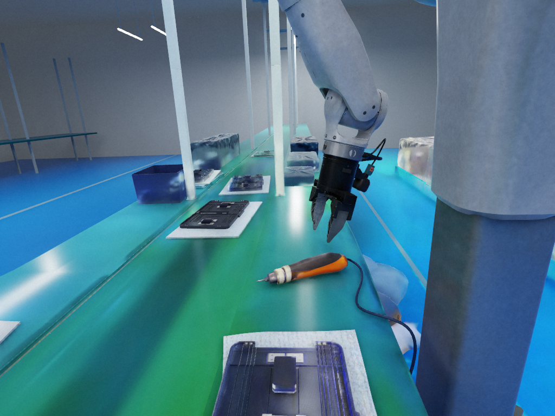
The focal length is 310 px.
**Estimate depth: the dark blue bin at (161,176).
Options: 23.6cm | 122.2cm | 70.6cm | 40.8cm**
122.2cm

**Estimate depth: the white mat at (240,222).
Options: 48.7cm | 23.6cm | 207.0cm | 100.4cm**
100.4cm

**Estimate depth: the spot at pixel (370,415).
Options: 35.5cm | 76.6cm**
35.5cm

**Estimate depth: the dark cord at (412,366).
Options: 206.1cm | 50.8cm | 102.3cm | 415.1cm**
50.8cm

**Estimate depth: the spot at pixel (367,64).
Options: 71.6cm | 50.5cm**
50.5cm

**Estimate depth: the spot at pixel (304,162).
Options: 175.7cm | 92.6cm | 333.4cm | 632.6cm**
175.7cm

**Find the distance between the spot at pixel (139,322) and the camera.
Options: 54.6cm | 119.5cm**
54.6cm

**how far away is the spot at pixel (528,106) from the camera in this shot
Options: 3.6cm | 15.1cm | 7.3cm | 31.0cm**
31.0cm

